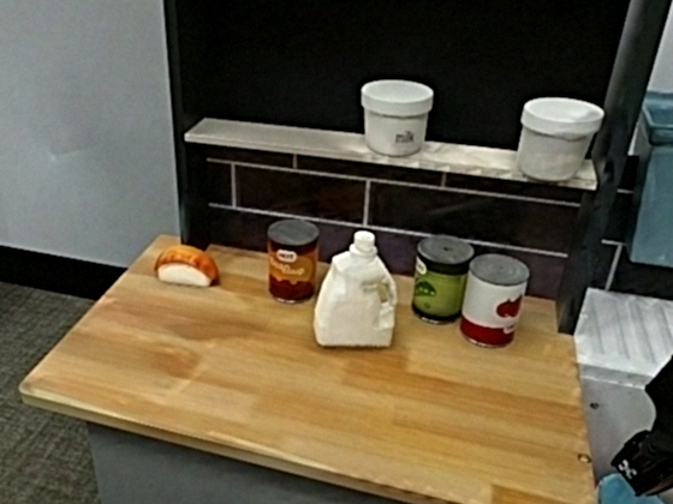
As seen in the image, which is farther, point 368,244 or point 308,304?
point 308,304

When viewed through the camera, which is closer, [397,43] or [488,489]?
[488,489]

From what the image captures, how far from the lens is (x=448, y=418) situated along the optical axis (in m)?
0.475

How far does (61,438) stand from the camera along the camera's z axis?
3.784 feet

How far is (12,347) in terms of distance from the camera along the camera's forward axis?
1359 mm

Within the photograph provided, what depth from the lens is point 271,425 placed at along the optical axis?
456 mm

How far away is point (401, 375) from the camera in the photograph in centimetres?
51.1

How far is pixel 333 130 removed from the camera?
58.4cm

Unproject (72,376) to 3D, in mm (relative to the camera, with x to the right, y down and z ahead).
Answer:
(-198, 94, 484)

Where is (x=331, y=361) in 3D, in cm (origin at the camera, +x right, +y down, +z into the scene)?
(-0.5, 8.5, 51.9)

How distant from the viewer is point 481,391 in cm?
50.1

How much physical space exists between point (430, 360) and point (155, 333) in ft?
0.721

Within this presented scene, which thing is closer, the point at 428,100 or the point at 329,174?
the point at 428,100

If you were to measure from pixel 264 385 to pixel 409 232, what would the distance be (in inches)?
7.99

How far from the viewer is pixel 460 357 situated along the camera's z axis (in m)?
0.535

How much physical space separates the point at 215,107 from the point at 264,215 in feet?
0.363

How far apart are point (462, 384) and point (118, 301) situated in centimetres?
29.3
